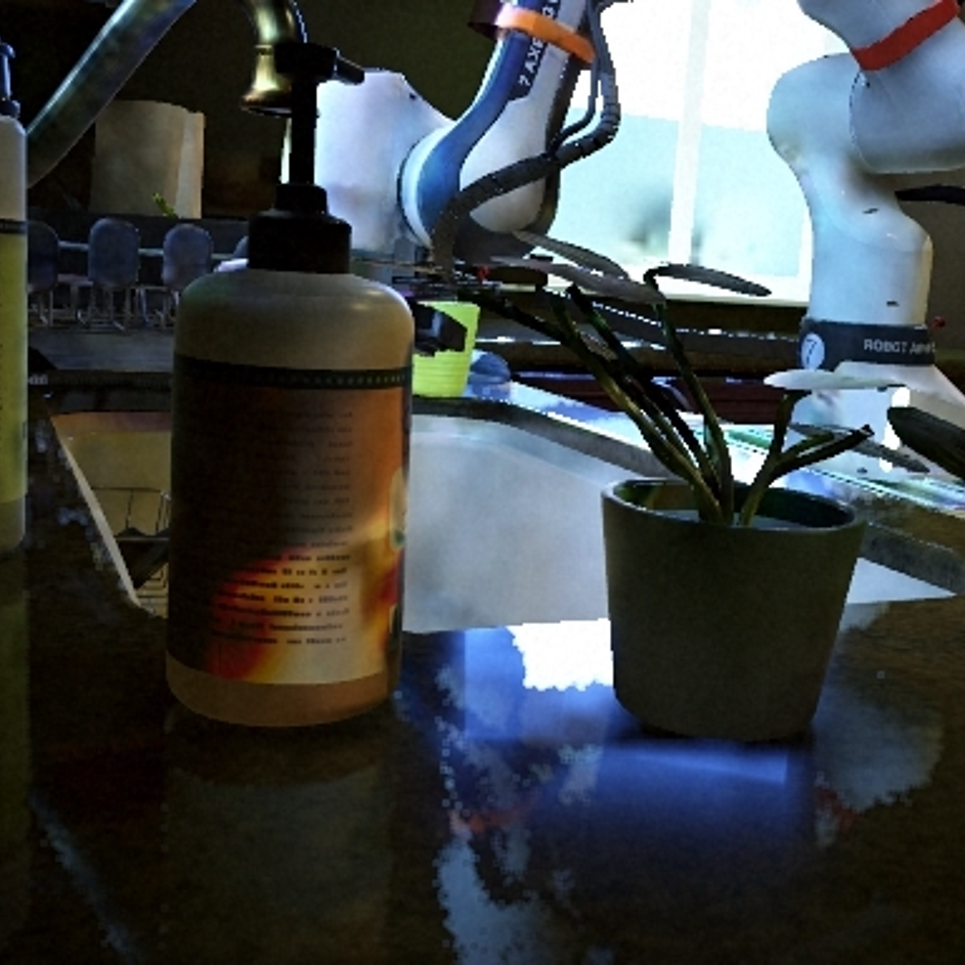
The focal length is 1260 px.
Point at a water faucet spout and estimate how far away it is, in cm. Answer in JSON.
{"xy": [94, 96], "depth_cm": 61.5}
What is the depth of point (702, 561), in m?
0.354
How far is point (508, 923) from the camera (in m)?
0.261
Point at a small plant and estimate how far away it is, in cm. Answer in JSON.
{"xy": [732, 614], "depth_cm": 35.7}
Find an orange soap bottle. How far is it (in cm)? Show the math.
Pixel: (325, 601)
Edges: (281, 726), (296, 271)
Apparent size = √((296 − 281)² + (726 − 271)²) = 455 px
True size ≈ 12.5 cm
Distance = focal length × true size ÷ apparent size = 1260 × 12.5 ÷ 455 = 34.6 cm
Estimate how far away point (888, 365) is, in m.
1.160
